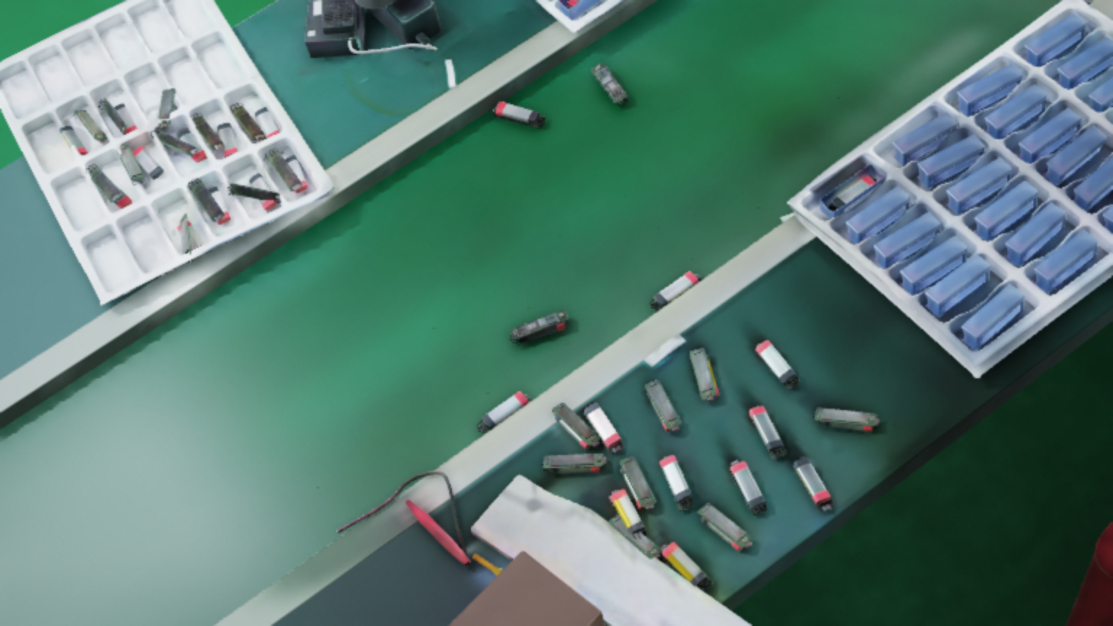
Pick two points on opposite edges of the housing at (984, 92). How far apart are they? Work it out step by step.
Real span ≈ 8.4 cm
Edges: (958, 107), (1021, 73)
Span in the image = sqrt((1021 - 958)^2 + (107 - 73)^2) = 72 px
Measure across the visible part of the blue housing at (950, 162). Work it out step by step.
Real span ≈ 8.3 cm
Edges: (918, 178), (983, 146)
Span in the image = sqrt((983 - 918)^2 + (178 - 146)^2) = 72 px
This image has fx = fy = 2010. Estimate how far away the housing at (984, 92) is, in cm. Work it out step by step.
Distance = focal length * real span / span in the image = 2010 * 8.4 / 72 = 234.5 cm
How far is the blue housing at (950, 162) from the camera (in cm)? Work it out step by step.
Distance = focal length * real span / span in the image = 2010 * 8.3 / 72 = 231.7 cm
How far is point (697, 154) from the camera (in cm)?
247.9
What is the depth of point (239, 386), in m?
2.372
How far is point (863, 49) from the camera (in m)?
2.540
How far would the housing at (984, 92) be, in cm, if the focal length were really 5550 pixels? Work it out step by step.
Distance = focal length * real span / span in the image = 5550 * 8.4 / 72 = 647.5 cm
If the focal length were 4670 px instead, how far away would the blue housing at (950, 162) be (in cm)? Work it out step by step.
Distance = focal length * real span / span in the image = 4670 * 8.3 / 72 = 538.3 cm
